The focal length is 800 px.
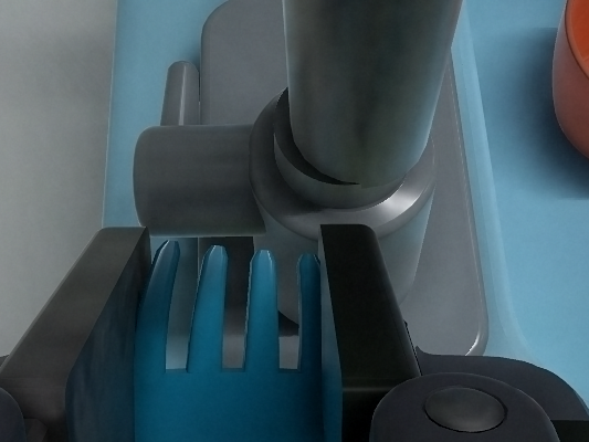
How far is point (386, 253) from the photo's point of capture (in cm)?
10.9

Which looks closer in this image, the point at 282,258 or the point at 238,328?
the point at 282,258

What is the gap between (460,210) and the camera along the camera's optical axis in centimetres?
14.5

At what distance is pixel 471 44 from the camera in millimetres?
178

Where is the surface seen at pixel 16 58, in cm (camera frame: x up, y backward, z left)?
(6.0, -29.6, 10.3)

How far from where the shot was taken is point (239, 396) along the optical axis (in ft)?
0.292

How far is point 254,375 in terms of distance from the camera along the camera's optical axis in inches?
3.51

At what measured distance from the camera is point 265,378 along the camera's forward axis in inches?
3.52

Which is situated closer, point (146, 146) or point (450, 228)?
point (146, 146)

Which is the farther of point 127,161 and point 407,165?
point 127,161

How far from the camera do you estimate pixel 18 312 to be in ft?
0.844

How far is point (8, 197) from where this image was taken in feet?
0.897

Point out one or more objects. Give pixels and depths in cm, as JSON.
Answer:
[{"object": "blue toy fork", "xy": [258, 390], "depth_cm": 8.9}]

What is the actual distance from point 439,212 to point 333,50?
76 millimetres

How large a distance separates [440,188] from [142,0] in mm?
85

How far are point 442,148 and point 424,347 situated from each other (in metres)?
0.038

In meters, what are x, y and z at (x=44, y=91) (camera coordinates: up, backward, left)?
(0.047, -0.290, 0.090)

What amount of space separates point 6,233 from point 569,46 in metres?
0.184
